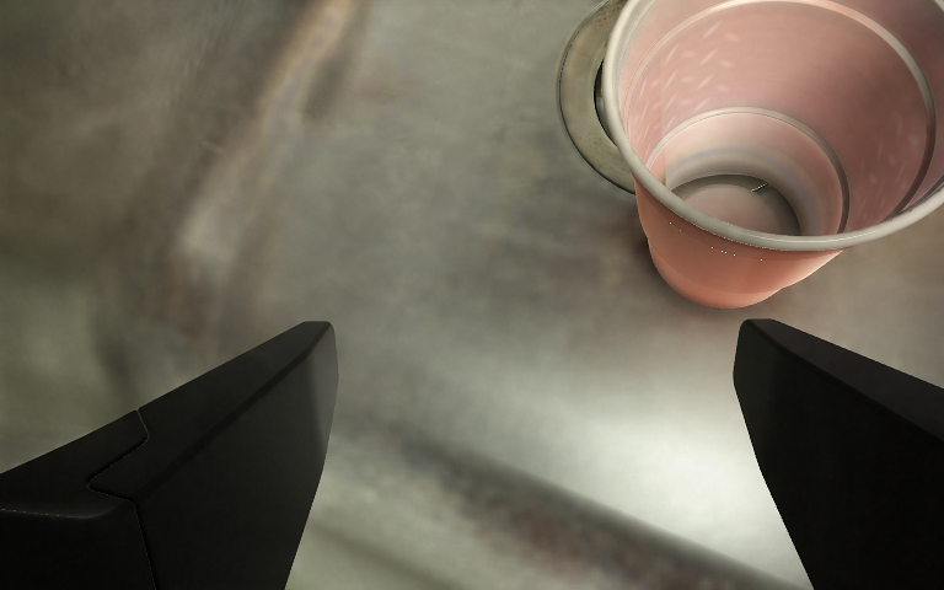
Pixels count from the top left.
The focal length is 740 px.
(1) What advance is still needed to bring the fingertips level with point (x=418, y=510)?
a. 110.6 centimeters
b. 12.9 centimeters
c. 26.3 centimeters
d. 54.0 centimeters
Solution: b
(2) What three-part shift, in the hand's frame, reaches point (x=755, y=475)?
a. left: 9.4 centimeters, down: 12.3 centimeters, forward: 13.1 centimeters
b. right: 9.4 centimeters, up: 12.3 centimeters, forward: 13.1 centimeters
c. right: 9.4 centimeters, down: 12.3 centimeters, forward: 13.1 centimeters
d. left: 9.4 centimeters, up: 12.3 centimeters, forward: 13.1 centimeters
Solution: c
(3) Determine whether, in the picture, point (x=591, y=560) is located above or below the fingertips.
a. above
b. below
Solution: b
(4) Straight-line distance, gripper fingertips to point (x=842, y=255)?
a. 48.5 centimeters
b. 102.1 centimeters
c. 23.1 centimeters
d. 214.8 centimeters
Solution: c
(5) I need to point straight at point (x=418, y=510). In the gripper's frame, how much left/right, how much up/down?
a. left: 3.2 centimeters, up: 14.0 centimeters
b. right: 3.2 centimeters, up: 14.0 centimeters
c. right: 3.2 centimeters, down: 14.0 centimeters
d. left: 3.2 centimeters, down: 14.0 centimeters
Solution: d
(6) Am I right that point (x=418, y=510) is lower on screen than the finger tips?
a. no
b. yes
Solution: b
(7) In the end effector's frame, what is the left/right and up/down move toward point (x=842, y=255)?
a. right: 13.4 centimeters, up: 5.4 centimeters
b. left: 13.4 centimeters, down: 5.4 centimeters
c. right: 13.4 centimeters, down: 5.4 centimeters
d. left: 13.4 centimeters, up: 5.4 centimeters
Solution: c
